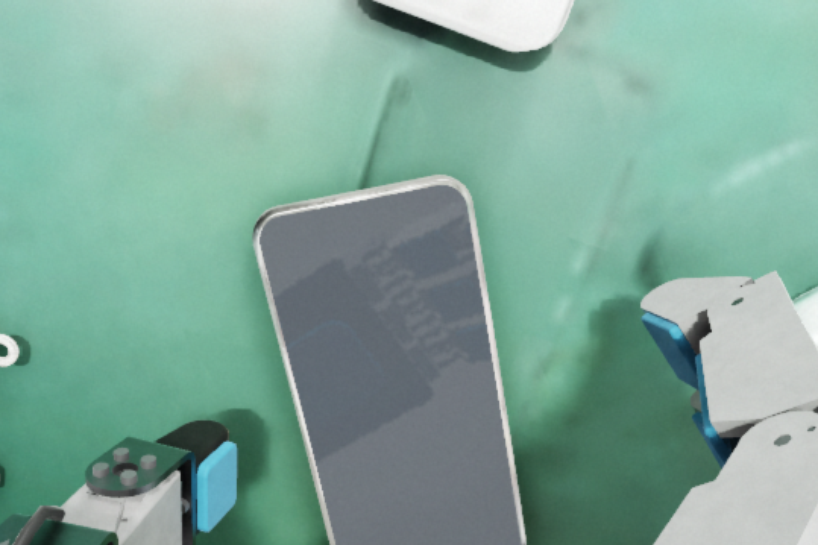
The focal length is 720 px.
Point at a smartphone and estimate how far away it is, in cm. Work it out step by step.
Pixel: (387, 275)
Edge pixels: (294, 407), (499, 367)
Apparent span = √((499 − 294)² + (407 − 367)²) = 209 px
Real span ≈ 7.4 cm
Depth = focal length × real span / apparent span = 720 × 7.4 / 209 = 25.5 cm
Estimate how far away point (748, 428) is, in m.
0.131
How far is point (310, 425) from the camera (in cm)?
26.1
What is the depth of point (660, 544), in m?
0.117
